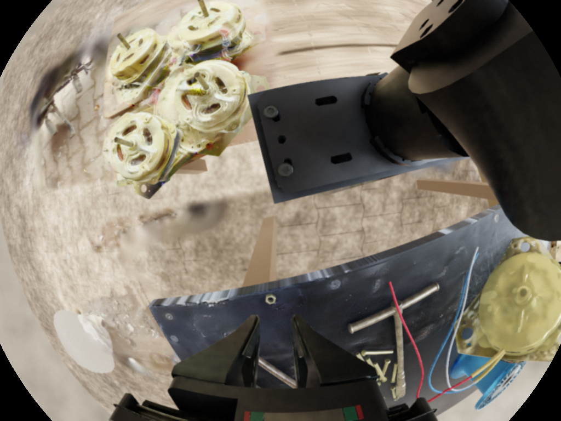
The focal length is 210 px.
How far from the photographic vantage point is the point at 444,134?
0.243 feet

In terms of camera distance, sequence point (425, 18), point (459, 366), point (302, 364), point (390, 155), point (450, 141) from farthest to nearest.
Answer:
point (459, 366)
point (390, 155)
point (302, 364)
point (450, 141)
point (425, 18)

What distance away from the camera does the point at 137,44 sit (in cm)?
25.0

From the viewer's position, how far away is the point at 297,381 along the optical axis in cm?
9.3

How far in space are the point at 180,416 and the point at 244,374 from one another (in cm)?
5.3

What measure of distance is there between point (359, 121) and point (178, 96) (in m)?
0.283

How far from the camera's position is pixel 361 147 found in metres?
0.131

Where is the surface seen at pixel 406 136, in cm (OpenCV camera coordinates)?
(6.6, -3.9, 9.4)

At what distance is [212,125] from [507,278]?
442 millimetres

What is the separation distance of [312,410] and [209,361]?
41 mm

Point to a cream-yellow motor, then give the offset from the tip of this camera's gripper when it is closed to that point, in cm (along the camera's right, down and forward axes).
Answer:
[145, 45], offset (-24.7, -38.1, 12.6)

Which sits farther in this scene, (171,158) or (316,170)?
(171,158)

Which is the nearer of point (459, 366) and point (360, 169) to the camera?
point (360, 169)

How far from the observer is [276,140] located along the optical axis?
0.427ft

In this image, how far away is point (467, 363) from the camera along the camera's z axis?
7.13 inches

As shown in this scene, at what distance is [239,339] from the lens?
87 millimetres

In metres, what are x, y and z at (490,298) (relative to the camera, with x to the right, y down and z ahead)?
(0.238, 0.100, 0.144)

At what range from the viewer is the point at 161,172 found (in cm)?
32.0
